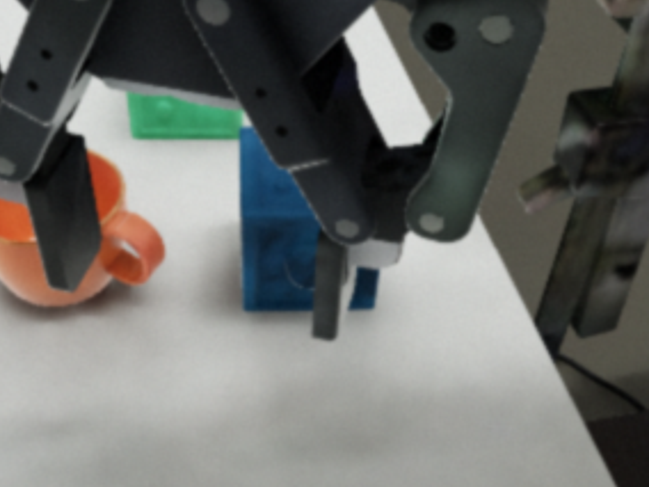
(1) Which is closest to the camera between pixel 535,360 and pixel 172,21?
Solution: pixel 172,21
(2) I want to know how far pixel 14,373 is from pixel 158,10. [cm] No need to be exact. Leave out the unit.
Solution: 21
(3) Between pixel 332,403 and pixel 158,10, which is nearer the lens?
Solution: pixel 158,10
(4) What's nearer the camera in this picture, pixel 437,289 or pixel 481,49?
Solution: pixel 481,49
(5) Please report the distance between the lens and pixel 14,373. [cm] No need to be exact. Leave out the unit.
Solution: 34
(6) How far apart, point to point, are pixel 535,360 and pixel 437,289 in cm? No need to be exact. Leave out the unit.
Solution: 5
